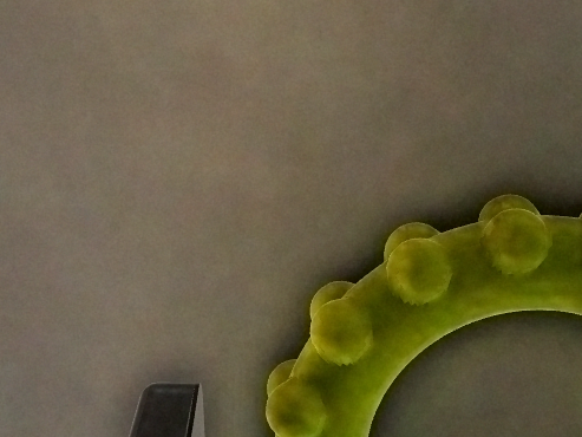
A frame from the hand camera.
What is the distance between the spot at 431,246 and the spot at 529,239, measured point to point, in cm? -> 1.1 centimeters.
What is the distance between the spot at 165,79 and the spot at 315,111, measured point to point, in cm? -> 1.8 centimeters.
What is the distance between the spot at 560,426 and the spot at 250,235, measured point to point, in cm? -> 4.8 centimeters.
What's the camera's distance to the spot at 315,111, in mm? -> 161 millimeters.
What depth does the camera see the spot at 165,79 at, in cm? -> 15.9 centimeters.
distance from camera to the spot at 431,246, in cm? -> 15.4 centimeters.
